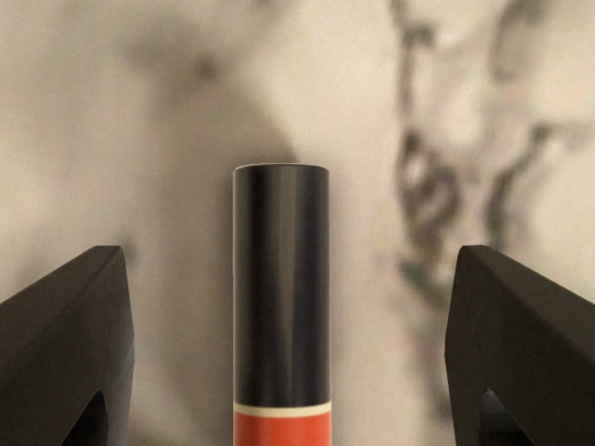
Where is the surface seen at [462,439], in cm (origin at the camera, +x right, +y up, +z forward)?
(1.6, -2.1, 7.9)

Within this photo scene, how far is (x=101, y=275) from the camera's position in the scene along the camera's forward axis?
7.0 cm

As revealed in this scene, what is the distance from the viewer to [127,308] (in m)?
0.082

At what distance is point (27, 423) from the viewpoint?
0.168ft

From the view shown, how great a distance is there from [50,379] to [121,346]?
0.078 ft

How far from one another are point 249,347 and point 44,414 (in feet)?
0.193

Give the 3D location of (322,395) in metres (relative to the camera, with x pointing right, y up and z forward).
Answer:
(0.003, -0.024, 0.114)

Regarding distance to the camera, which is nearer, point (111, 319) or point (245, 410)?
point (111, 319)

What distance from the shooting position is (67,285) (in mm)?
65

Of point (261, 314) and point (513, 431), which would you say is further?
point (261, 314)

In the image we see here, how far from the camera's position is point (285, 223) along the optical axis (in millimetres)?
112

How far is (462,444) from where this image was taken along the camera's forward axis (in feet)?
0.260

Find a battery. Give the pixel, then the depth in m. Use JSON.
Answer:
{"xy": [279, 224], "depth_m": 0.112}

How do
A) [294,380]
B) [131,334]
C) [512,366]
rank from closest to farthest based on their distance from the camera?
[512,366] → [131,334] → [294,380]

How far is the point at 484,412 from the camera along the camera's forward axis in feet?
0.240

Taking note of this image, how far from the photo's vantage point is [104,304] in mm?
71
